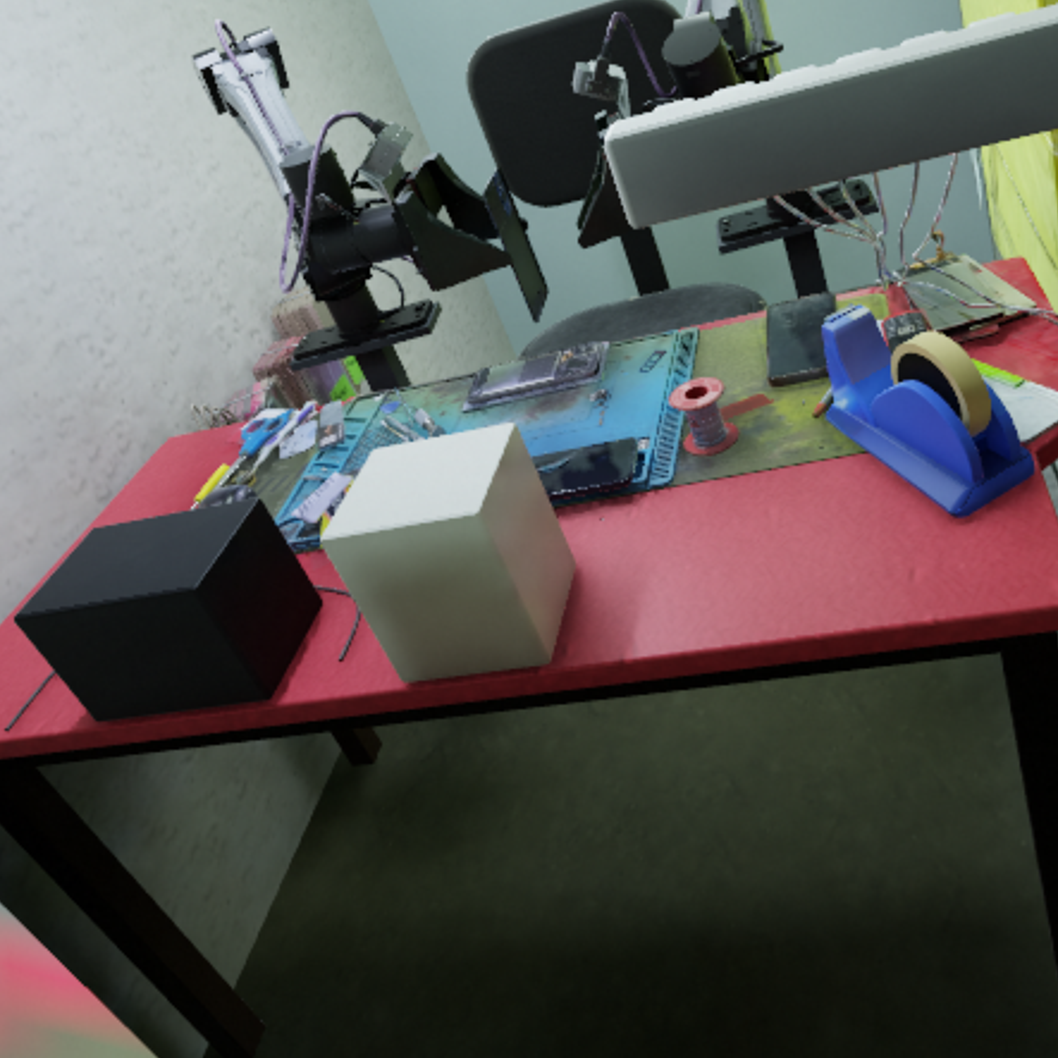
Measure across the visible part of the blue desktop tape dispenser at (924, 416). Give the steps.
Real size ≈ 20.4 cm
Endpoints: (824, 339), (1016, 487)
Size in the image = sqrt((1016 - 824)^2 + (487 - 339)^2) = 242 px
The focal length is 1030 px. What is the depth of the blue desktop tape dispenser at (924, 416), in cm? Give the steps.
Distance = focal length * real size / size in the image = 1030 * 20.4 / 242 = 86.8 cm
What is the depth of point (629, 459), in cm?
96.2
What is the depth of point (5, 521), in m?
1.140
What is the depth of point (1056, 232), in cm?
131.1
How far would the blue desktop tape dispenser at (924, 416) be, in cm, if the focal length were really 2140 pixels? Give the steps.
Distance = focal length * real size / size in the image = 2140 * 20.4 / 242 = 180.4 cm
